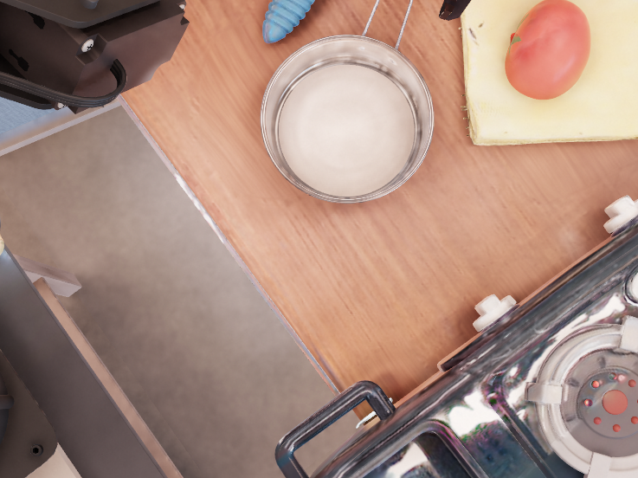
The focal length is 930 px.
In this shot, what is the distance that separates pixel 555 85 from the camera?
53.3 cm

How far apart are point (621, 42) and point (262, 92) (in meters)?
0.21

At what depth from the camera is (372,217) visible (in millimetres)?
549

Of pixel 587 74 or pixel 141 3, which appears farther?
pixel 587 74

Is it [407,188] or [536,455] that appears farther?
[407,188]

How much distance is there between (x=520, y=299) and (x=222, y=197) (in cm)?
18.4

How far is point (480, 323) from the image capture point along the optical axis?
0.51 meters

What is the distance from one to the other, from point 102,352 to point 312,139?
2.594 ft

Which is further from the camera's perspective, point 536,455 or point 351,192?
point 351,192

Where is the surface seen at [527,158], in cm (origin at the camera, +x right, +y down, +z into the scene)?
(12.2, -4.7, 55.2)

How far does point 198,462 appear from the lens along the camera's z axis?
4.053 ft

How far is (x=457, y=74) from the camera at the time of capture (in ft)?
1.83

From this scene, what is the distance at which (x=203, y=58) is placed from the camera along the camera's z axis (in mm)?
563

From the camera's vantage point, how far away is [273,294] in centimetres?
54.4

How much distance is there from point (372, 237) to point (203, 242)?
0.75 m

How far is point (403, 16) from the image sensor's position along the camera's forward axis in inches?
22.20

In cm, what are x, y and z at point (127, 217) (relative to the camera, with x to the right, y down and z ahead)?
(-26.5, -2.9, 127.9)
